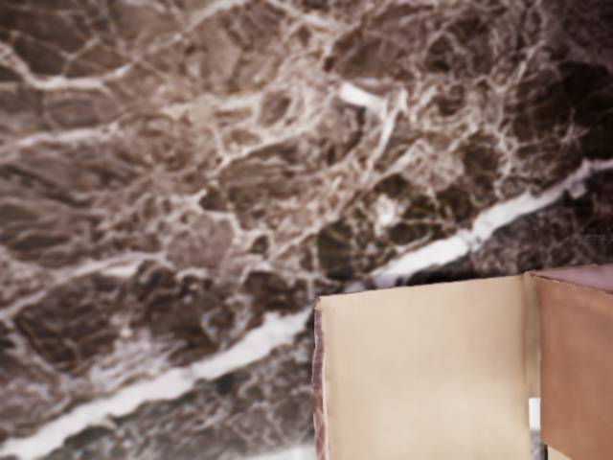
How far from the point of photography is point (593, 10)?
138 millimetres

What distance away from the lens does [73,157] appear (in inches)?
4.59

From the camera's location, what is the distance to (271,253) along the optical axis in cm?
12.6

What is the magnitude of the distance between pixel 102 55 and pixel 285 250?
0.181ft

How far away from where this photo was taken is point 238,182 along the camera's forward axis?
123 millimetres

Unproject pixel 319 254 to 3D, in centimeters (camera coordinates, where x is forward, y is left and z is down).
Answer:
(12.8, -0.3, 0.5)

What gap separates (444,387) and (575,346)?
0.029 meters

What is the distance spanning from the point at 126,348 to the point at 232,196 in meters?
0.039

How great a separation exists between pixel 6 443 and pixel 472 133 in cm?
12.0

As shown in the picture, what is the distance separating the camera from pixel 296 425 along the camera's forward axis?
129 mm

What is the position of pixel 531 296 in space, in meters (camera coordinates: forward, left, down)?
(0.136, -0.053, 0.016)

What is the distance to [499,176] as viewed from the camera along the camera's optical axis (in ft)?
0.445

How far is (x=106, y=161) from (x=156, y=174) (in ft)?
0.033

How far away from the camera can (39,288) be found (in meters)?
0.116

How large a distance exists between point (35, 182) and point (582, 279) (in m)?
0.115

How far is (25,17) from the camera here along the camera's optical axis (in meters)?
0.113

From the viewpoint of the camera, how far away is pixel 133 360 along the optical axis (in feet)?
0.396

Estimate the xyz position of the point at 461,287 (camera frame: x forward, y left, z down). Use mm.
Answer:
(130, -35, 13)
